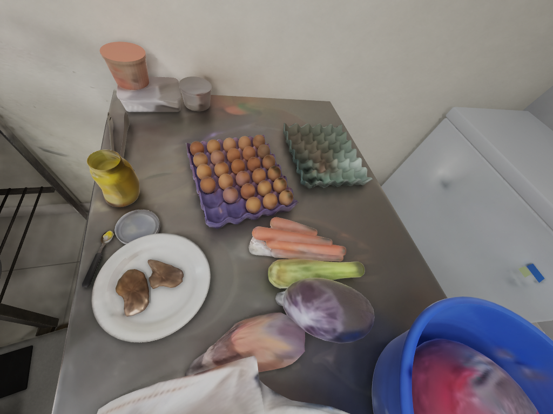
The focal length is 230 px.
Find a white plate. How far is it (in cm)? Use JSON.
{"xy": [179, 254], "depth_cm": 56.1}
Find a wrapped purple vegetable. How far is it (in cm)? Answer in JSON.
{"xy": [315, 315], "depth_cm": 46.0}
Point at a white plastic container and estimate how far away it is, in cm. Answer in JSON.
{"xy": [156, 101], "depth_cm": 78.7}
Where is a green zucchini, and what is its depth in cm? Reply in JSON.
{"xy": [312, 268], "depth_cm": 55.0}
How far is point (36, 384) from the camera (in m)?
0.862
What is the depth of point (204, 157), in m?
0.666
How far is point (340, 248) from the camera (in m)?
0.607
